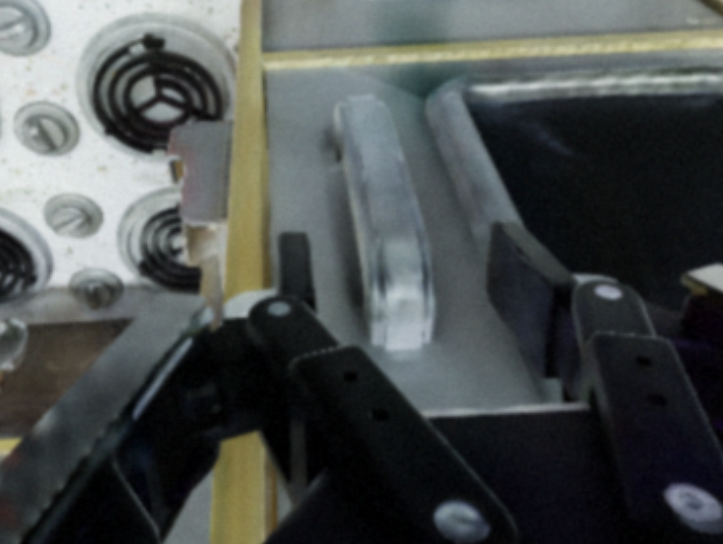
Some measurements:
Which sits in front relative to the camera, the spot at <374, 389> or the spot at <412, 100>?

I'd say the spot at <374, 389>.

Which sits in front relative to the camera, the spot at <368, 538> or the spot at <471, 274>?

I'd say the spot at <368, 538>.

Which sits in front relative to the camera, the spot at <548, 344> or the spot at <303, 445>?

I'd say the spot at <303, 445>.

I'd like to know the distance between the spot at <374, 389> and the spot at <412, 100>.

About 21.6 centimetres.

Determine the distance from the spot at <471, 274> to the spot at <548, 344>.

approx 7.1 centimetres

Check whether the distance from the camera to the spot at <348, 288> exceeds 40 centimetres.

No.

